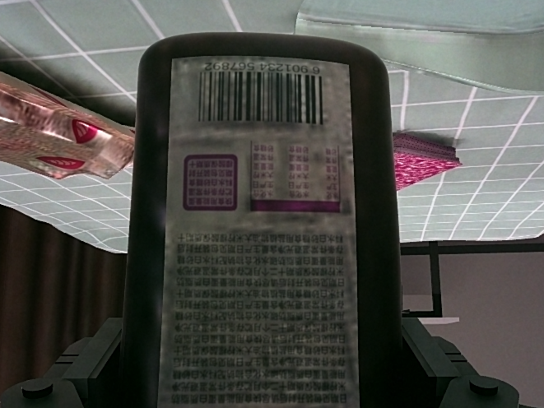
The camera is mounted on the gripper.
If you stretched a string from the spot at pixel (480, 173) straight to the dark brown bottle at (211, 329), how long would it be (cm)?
The actual distance between the spot at pixel (480, 173) and the dark brown bottle at (211, 329) is close to 42.5 centimetres.
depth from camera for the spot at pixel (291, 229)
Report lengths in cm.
The camera sees the spot at pixel (291, 229) at a depth of 12.5 centimetres.
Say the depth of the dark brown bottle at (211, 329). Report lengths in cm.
The photo places the dark brown bottle at (211, 329) at a depth of 12.0 centimetres.
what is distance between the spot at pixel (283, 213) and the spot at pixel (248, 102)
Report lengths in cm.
A straight line from the spot at pixel (283, 213) to the spot at pixel (248, 102) would be 2.6 centimetres long.
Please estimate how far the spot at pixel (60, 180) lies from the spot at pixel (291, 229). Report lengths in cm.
The spot at pixel (60, 180) and the spot at pixel (291, 229) are 44.2 centimetres apart.
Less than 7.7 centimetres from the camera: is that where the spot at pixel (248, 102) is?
nope
